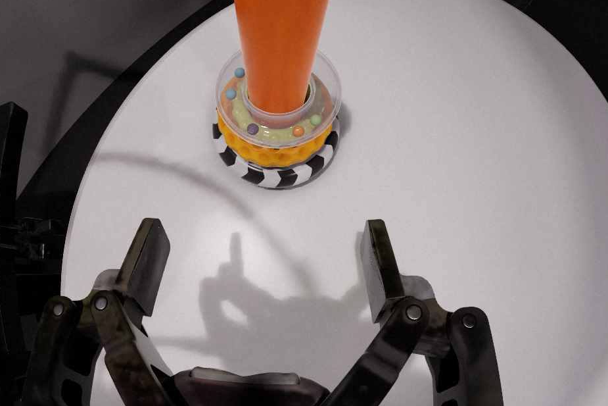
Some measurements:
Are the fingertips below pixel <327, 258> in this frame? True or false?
False
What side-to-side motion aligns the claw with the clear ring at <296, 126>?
Right: 1.6 cm
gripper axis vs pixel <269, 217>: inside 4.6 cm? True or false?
False
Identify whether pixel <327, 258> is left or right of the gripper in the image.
Right
